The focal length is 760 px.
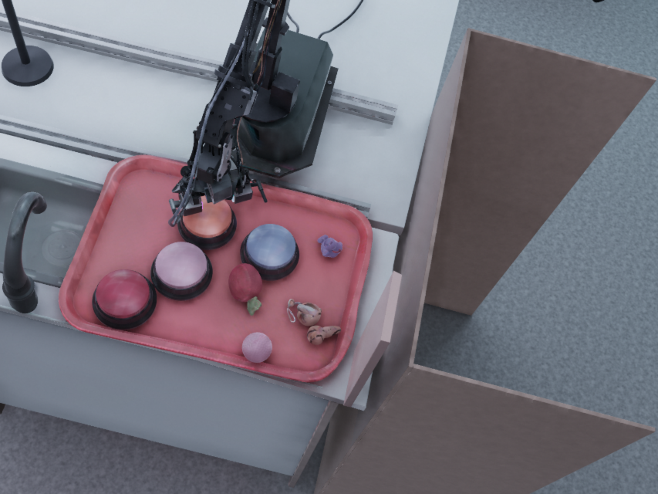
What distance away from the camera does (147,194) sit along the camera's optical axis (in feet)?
3.825

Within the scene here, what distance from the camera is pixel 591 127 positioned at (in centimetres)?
128.3

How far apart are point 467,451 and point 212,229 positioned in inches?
19.50

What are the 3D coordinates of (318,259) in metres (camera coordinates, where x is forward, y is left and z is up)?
(1.155, 0.017, -0.019)

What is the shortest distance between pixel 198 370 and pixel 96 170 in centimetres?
35.3

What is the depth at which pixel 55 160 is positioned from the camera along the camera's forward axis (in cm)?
117.8

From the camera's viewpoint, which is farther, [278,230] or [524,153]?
[524,153]

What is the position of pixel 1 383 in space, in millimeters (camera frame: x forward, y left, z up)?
(1466, 639, -266)

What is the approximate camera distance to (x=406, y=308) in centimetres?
102.5

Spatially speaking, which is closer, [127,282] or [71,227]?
[127,282]

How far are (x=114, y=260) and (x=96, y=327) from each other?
0.114 meters

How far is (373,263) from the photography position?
117.3cm

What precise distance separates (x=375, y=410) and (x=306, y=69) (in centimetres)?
53.6

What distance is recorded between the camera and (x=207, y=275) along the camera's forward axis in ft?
3.590

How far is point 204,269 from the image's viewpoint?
1.081 meters

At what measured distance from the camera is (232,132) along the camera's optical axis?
1.194m

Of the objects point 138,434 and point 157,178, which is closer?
point 157,178
